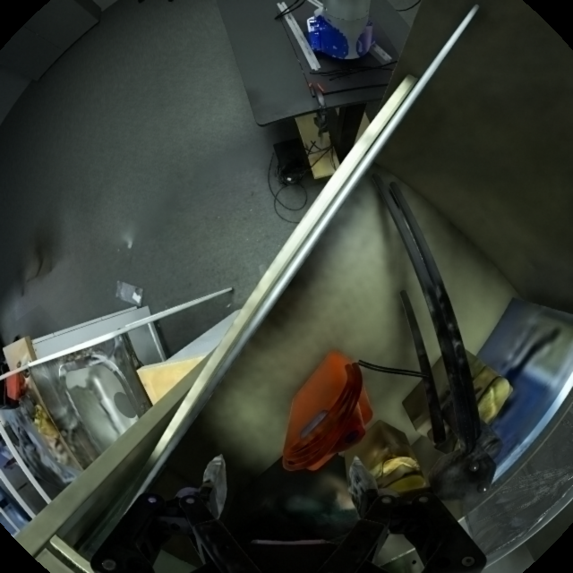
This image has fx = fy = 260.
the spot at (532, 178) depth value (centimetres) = 10.9
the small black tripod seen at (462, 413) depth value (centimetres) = 11.9
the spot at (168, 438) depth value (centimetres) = 16.8
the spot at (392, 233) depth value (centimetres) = 29.1
